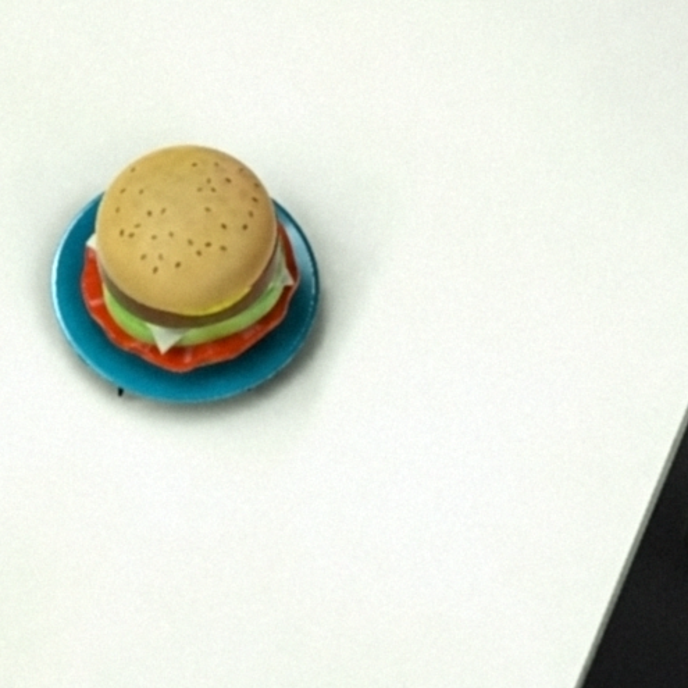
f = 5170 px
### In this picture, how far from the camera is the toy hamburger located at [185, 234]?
1.87 metres

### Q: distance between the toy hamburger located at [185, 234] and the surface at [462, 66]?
0.17 metres

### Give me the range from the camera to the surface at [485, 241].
1.96 metres

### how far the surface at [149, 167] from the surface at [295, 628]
0.18 metres

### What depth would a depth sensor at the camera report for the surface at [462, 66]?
1.99 metres

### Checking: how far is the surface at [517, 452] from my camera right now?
1.92 metres

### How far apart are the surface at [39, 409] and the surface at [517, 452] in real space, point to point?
0.18 metres

